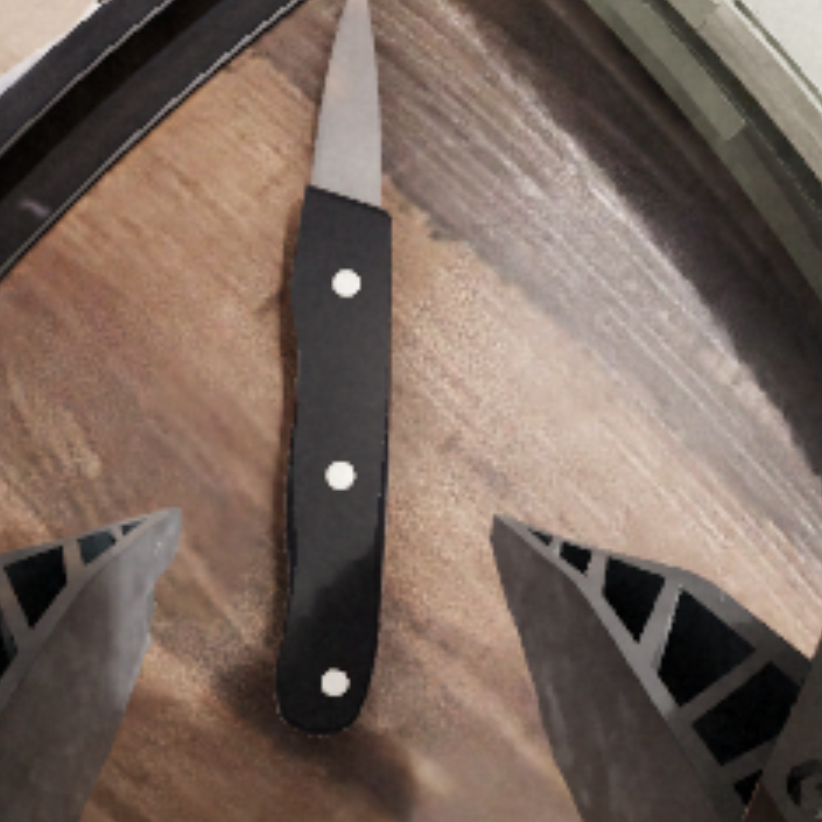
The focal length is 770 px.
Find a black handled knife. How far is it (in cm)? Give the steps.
Position in the image: (351, 271)
Edge pixels: (298, 349), (391, 353)
Span in the image = √((391 - 298)² + (353 - 349)²) = 93 px
True span ≈ 2.0 cm
Depth = focal length × true span / span in the image = 770 × 2.0 / 93 = 16.6 cm
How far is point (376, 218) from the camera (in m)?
0.164
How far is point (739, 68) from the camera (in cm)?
13.6
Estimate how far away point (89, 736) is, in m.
0.077
